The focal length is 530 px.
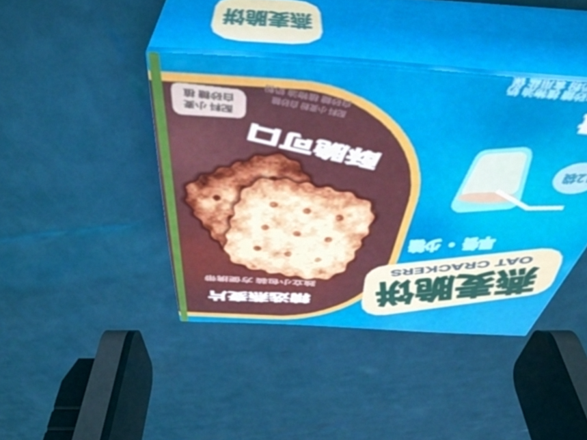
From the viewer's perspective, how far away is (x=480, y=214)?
7.70 inches

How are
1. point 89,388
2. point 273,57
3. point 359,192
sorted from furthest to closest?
point 359,192, point 273,57, point 89,388

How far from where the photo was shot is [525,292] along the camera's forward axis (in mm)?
230

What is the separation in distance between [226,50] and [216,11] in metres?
0.025

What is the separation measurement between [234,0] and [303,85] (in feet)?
0.145

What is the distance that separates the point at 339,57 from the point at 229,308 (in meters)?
0.128

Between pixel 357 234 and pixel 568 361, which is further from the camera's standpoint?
pixel 357 234

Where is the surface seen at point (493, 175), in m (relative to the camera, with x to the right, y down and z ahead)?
(0.068, -0.015, 0.182)

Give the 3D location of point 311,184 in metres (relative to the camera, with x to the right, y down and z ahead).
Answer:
(0.006, -0.012, 0.184)

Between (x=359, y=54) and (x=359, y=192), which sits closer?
(x=359, y=54)

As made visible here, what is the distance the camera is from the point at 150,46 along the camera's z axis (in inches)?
5.90

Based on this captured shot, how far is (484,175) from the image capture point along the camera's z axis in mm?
182

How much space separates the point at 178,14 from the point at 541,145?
124 millimetres

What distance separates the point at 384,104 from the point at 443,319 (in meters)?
0.123

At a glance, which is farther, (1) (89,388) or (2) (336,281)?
(2) (336,281)

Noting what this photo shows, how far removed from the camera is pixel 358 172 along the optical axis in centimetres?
18.0

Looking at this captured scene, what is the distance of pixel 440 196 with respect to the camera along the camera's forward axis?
0.189 m

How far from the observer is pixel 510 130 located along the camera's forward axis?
0.168 meters

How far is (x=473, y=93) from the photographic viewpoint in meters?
0.159

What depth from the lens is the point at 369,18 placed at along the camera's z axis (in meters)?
0.172

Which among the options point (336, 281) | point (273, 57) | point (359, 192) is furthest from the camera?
point (336, 281)

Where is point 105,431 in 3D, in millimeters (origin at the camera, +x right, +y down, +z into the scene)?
(-34, 38, 97)

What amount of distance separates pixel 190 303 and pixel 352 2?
139mm
